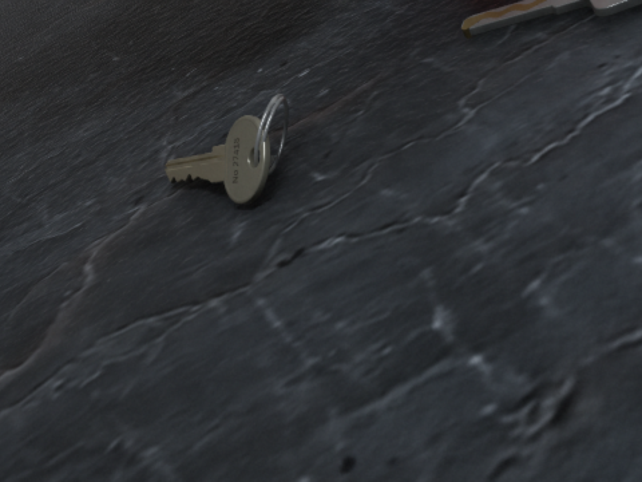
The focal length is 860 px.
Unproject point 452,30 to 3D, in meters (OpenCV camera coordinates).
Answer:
(0.032, -0.052, 0.210)

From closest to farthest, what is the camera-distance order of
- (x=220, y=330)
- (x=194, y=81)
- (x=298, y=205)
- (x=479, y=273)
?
(x=479, y=273)
(x=220, y=330)
(x=298, y=205)
(x=194, y=81)

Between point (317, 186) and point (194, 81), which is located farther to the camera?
point (194, 81)

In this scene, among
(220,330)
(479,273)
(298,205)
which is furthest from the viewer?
(298,205)

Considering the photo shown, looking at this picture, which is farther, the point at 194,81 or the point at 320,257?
the point at 194,81

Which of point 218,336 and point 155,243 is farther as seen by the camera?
point 155,243

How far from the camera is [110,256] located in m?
0.198

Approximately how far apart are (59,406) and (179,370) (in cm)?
2.6

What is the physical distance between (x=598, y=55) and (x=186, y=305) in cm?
9.4

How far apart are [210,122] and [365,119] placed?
0.059 meters

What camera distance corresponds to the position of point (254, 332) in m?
0.148

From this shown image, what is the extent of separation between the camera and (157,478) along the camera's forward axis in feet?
0.426

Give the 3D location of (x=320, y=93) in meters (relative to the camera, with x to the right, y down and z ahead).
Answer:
(0.000, -0.037, 0.217)

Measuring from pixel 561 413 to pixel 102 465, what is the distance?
0.243 feet

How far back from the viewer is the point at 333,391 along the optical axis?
127mm

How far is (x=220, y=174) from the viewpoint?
0.192 m

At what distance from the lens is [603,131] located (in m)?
0.147

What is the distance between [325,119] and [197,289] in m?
0.057

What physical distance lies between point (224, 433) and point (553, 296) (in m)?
0.053

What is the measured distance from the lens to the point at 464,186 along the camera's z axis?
0.154 metres

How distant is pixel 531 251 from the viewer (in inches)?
5.17

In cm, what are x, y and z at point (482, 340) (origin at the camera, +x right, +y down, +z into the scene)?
(2.3, 1.4, 12.1)

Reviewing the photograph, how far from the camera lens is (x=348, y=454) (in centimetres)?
11.6
